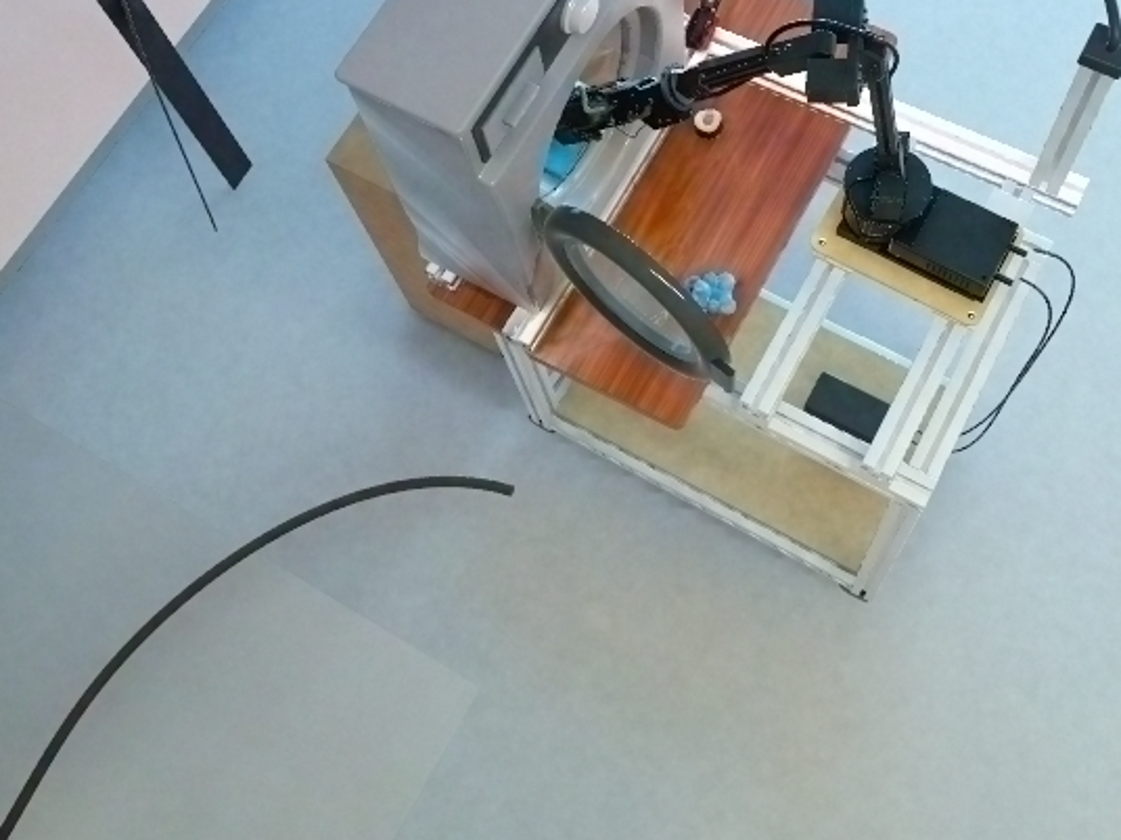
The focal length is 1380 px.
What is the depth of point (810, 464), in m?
2.201
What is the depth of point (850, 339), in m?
2.293
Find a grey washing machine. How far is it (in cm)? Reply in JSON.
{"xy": [433, 67], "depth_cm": 127.3}
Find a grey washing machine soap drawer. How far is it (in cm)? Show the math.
Position in the image: (519, 99)
Edge pixels: (486, 146), (541, 61)
Size in the image = sqrt((541 - 486)**2 + (146 - 61)**2) = 101 px
True size ~ 10.2 cm
Depth = focal length * true size / size in the image = 1380 * 10.2 / 101 = 139.4 cm
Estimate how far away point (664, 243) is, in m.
1.716
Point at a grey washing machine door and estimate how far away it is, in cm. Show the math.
Position in the image: (645, 314)
Edge pixels: (544, 202), (733, 392)
Size in the image = sqrt((733 - 544)**2 + (392 - 202)**2) = 268 px
True size ~ 28.2 cm
Depth = focal length * true size / size in the image = 1380 * 28.2 / 268 = 145.2 cm
